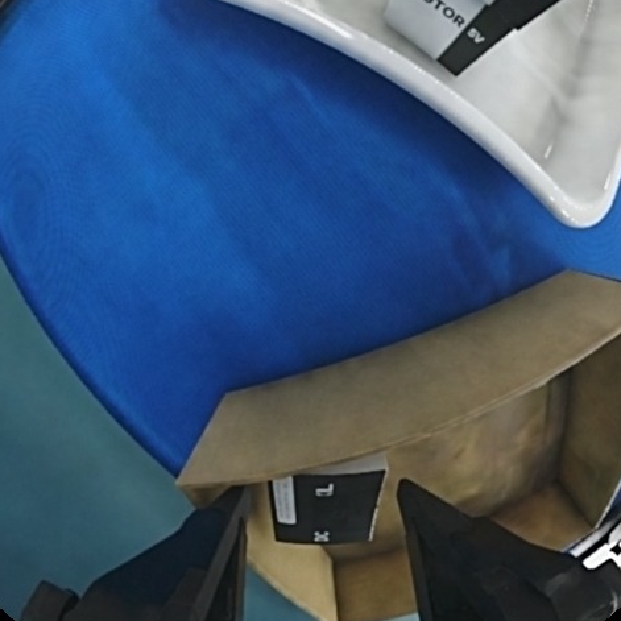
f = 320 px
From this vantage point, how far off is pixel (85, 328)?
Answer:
158 millimetres
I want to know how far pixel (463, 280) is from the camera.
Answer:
148 millimetres
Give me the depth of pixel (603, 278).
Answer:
116 millimetres
